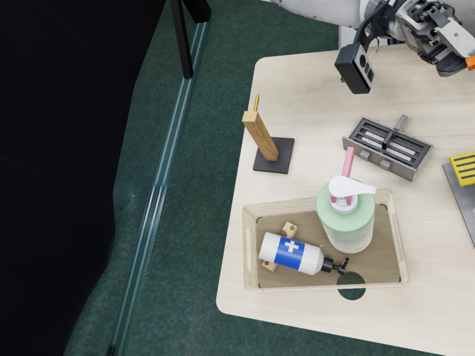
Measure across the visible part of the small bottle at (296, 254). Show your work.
Real size ≈ 14.9 cm
Edges: (262, 244), (344, 270)
Size in the image = √((344 - 262)² + (270 - 244)²) = 86 px
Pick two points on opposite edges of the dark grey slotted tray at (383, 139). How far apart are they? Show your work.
Real size ≈ 13.1 cm
Edges: (356, 127), (422, 157)
Size in the image = √((422 - 356)² + (157 - 127)²) = 72 px
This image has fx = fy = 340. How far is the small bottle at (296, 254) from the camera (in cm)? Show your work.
Distance from the camera = focal length × real size / size in the image = 340 × 14.9 / 86 = 58.9 cm
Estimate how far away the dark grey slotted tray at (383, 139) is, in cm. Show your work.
Distance from the camera = focal length × real size / size in the image = 340 × 13.1 / 72 = 61.9 cm
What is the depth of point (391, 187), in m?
0.632
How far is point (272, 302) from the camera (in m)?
0.628
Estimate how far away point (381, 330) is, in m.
0.556
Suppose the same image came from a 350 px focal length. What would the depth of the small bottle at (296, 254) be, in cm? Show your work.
Distance from the camera = focal length × real size / size in the image = 350 × 14.9 / 86 = 60.6 cm
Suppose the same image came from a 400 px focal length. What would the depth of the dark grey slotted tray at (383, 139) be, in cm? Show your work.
Distance from the camera = focal length × real size / size in the image = 400 × 13.1 / 72 = 72.8 cm
